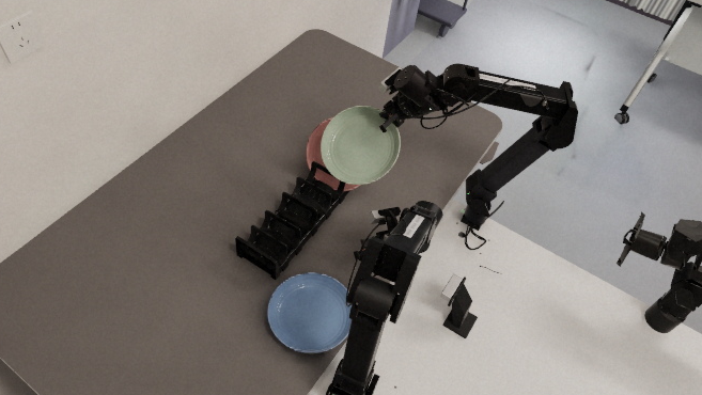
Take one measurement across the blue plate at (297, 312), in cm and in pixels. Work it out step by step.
True span ≈ 19.2 cm
Opposite edges: (309, 272), (309, 353)
Span in pixels = 353 - 272 = 81 px
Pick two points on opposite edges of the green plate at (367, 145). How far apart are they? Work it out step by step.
True span ≈ 19.5 cm
Opposite edges: (332, 118), (387, 172)
Span in pixels = √((387 - 332)² + (172 - 118)²) = 77 px
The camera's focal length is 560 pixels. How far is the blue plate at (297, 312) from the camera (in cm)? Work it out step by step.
Distance from the camera = focal length × true span / span in pixels = 560 × 19.2 / 81 = 132.7 cm
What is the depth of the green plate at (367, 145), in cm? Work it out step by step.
Distance from the camera = focal length × true span / span in pixels = 560 × 19.5 / 77 = 141.8 cm
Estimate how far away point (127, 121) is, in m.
1.429
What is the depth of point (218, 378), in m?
1.173
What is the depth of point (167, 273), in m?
1.317
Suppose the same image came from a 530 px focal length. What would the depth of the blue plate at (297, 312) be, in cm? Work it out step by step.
Distance from the camera = focal length × true span / span in pixels = 530 × 19.2 / 81 = 125.6 cm
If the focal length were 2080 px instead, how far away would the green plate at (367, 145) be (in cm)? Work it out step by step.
Distance from the camera = focal length × true span / span in pixels = 2080 × 19.5 / 77 = 526.8 cm
